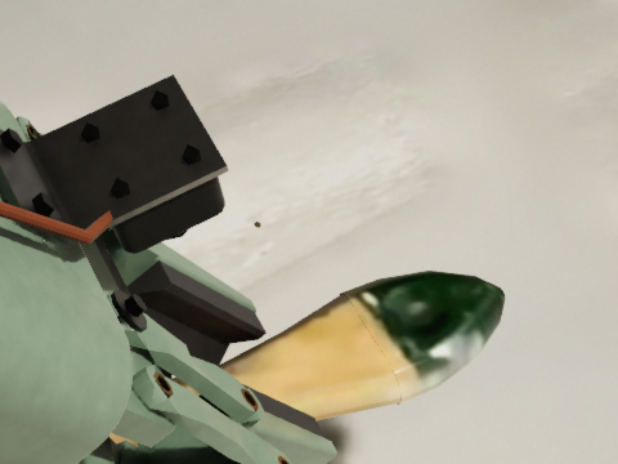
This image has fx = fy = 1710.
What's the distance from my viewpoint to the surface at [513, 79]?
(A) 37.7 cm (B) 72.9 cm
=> (B)
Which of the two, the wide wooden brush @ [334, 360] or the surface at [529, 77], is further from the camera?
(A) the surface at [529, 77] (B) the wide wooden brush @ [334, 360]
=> (A)
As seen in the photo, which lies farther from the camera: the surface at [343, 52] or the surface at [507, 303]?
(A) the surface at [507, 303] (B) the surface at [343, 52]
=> (B)
